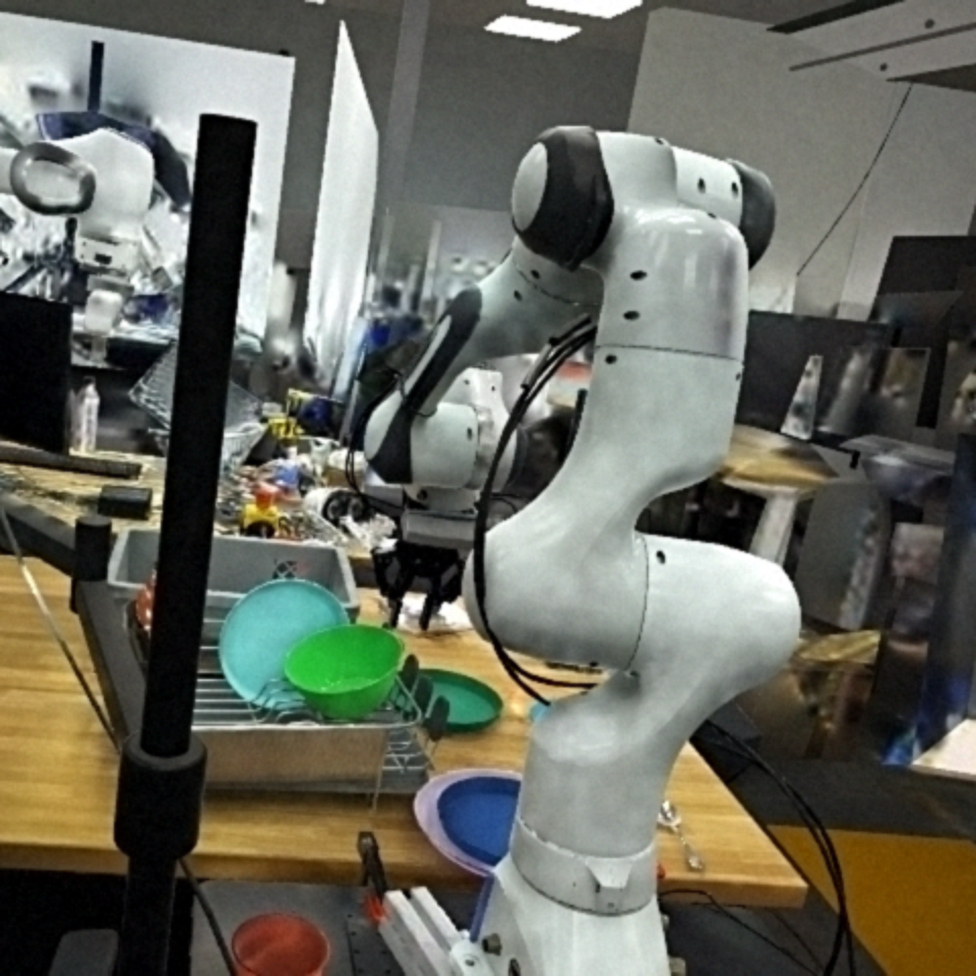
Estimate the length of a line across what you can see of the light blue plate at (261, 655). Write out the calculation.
Physical span: about 17.6 cm
Edge pixels: (221, 670), (323, 587)
Span in the image = sqrt((323 - 221)^2 + (670 - 587)^2) = 132 px
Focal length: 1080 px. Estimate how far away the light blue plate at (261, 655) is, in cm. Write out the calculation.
Distance from the camera = focal length * physical span / span in the image = 1080 * 17.6 / 132 = 144.0 cm
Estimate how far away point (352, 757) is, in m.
1.290
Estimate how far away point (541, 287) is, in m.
1.004
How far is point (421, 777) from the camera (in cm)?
137.9
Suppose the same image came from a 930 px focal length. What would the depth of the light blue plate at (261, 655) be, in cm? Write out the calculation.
Distance from the camera = focal length * physical span / span in the image = 930 * 17.6 / 132 = 124.0 cm
